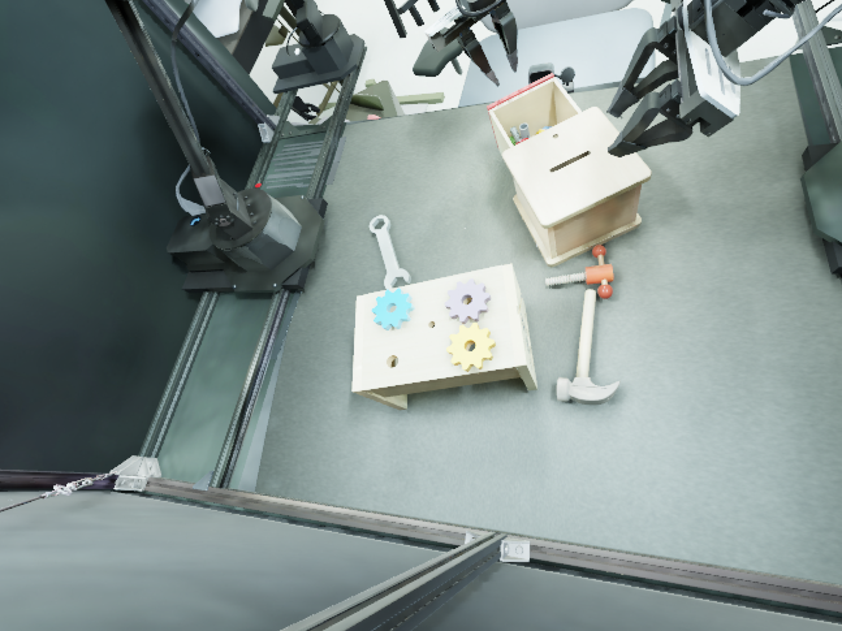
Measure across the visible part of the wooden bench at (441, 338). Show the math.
Actual size ~ 21.1 cm
Edges: (354, 352), (528, 326)
Size in the image = sqrt((528 - 354)**2 + (352 - 326)**2) = 176 px
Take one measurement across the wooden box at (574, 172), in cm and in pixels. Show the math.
Actual size ~ 27.6 cm
Edges: (529, 84), (609, 240)
Size in the image = sqrt((609 - 529)**2 + (240 - 84)**2) = 175 px
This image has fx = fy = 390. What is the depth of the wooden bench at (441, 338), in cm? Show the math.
Depth = focal length * actual size / size in the image = 390 * 21.1 / 176 = 46.8 cm
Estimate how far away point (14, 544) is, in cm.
29.8
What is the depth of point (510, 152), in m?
0.561
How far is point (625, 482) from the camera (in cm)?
45.9
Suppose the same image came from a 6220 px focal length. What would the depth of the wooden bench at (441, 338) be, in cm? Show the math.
Depth = focal length * actual size / size in the image = 6220 * 21.1 / 176 = 745.7 cm
